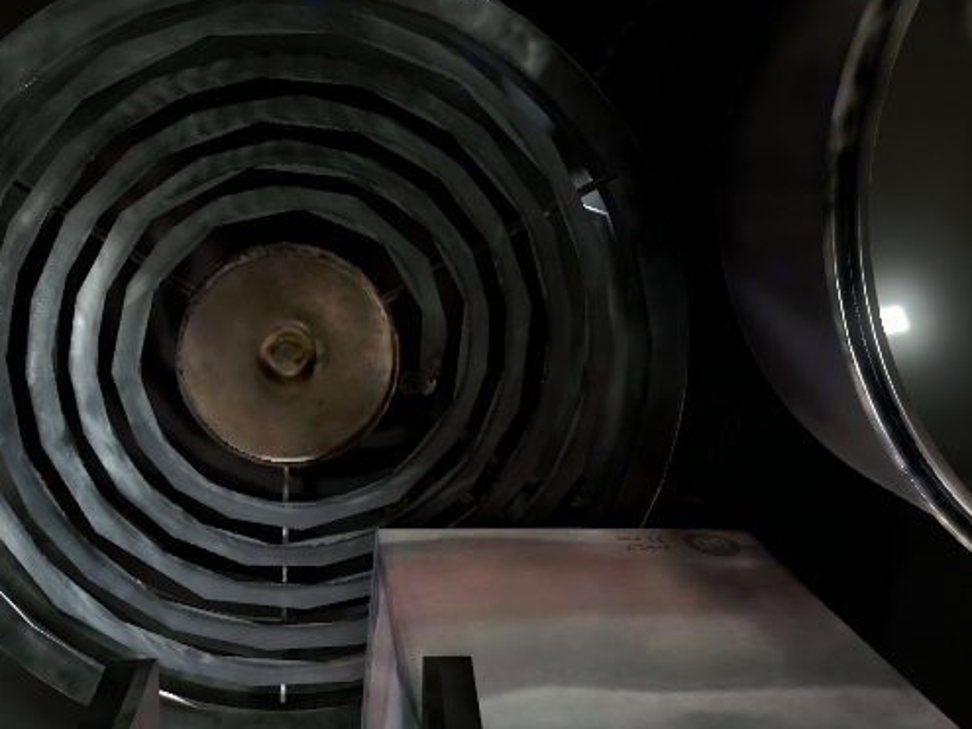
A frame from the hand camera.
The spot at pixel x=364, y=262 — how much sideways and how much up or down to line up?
right 0.8 cm, up 4.5 cm

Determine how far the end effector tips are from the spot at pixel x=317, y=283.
14.6 cm

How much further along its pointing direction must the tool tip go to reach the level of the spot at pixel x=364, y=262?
18.3 cm

